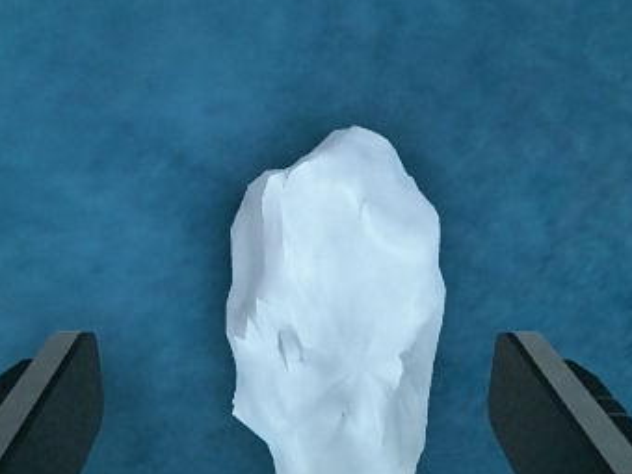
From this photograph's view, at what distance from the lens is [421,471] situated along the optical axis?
173 mm

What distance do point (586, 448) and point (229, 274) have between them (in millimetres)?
90

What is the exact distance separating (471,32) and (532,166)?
1.59 inches

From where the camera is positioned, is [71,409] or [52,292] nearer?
[71,409]

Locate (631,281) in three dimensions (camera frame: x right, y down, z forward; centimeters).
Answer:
(9.1, 1.2, 17.3)

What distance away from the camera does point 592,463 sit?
81mm

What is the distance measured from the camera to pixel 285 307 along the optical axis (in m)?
0.113

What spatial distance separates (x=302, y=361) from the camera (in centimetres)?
11.4

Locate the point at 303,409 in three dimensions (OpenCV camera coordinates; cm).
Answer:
(-0.3, 3.5, 11.8)

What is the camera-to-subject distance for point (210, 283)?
5.73 inches

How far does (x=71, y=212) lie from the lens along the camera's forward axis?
0.134m

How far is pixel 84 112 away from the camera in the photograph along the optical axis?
129 mm

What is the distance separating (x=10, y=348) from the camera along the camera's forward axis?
139 millimetres

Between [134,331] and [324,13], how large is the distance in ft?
0.307

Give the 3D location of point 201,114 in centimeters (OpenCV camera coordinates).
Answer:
(-2.9, -3.1, 13.5)

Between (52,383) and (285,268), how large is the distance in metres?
0.046

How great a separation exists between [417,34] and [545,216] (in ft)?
0.206

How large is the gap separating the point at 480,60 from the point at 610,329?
0.296 feet

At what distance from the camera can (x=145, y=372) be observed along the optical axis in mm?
148
